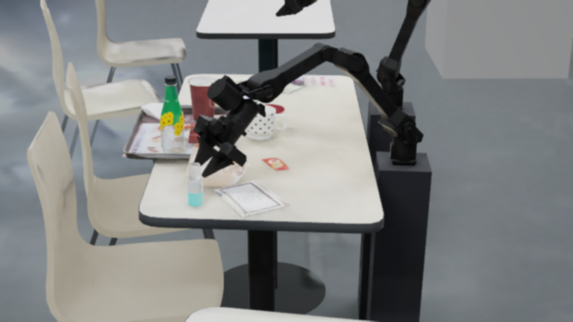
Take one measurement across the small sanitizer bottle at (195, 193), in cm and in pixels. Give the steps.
True span ≈ 7.4 cm
Endpoints: (195, 176), (195, 206)
Span in the image = 206 - 176 = 30 px
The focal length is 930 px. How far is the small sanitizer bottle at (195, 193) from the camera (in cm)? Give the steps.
Distance from the camera = focal length * true span / span in the image = 930 * 7.4 / 30 = 229.4 cm
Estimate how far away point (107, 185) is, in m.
3.145
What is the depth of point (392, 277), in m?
2.586
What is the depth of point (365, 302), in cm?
314.5
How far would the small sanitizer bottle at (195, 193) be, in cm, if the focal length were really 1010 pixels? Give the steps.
Distance from the camera = focal length * true span / span in the image = 1010 * 7.4 / 30 = 249.1 cm
